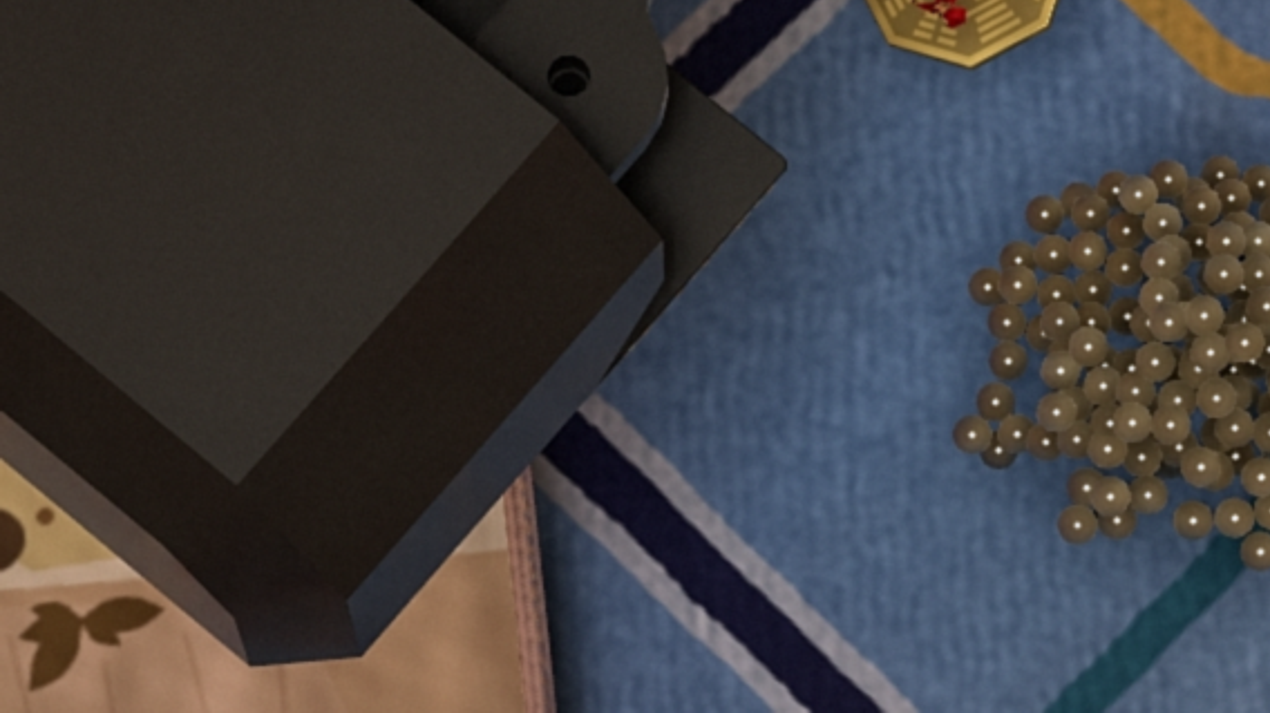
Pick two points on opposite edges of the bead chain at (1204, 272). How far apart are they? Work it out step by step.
Physical size ≈ 3.7 cm
Opposite edges: (1175, 478), (1222, 156)
Size in the image = √((1222 − 1175)² + (478 − 156)²) = 325 px
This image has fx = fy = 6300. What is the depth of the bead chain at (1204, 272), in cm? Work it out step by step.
Depth = focal length × physical size ÷ size in the image = 6300 × 3.7 ÷ 325 = 71.7 cm
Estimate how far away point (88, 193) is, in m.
0.427
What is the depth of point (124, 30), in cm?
43.0
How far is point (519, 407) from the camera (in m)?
0.433
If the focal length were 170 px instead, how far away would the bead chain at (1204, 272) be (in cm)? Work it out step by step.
Depth = focal length × physical size ÷ size in the image = 170 × 3.7 ÷ 325 = 1.9 cm
